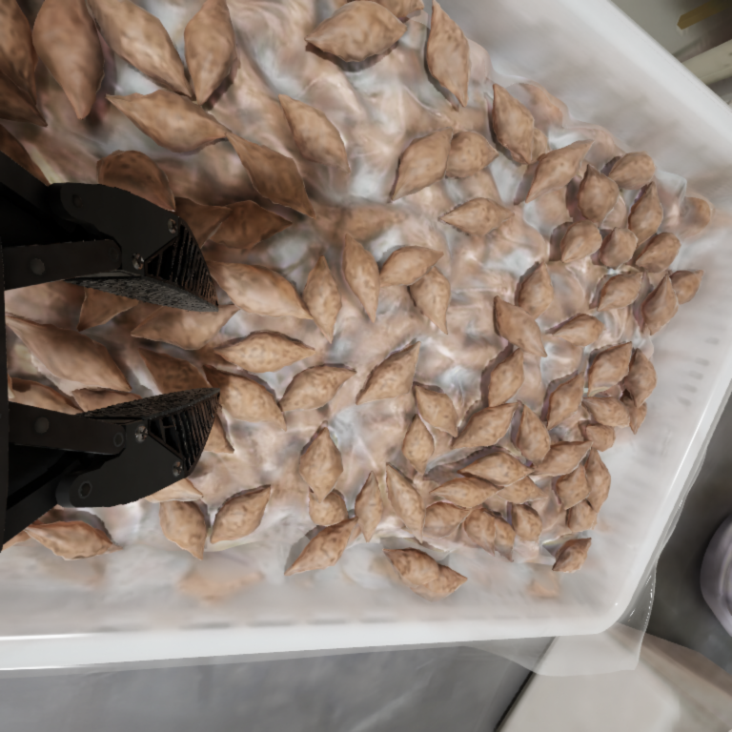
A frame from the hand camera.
Which is closer to the gripper's fingertips, the spot at (414, 177) or the spot at (485, 538)? -> the spot at (414, 177)
Looking at this photo, what's the depth of the spot at (537, 516)? No need to be exact. -> ~34 cm
To get my fingers lined up with the spot at (537, 516), which way and how far do I move sideways? No need to be exact. -> right: 20 cm
How much up or down, in tool terms, separates the jaws' aim from the spot at (537, 516)? No need to be exact. -> down: 13 cm
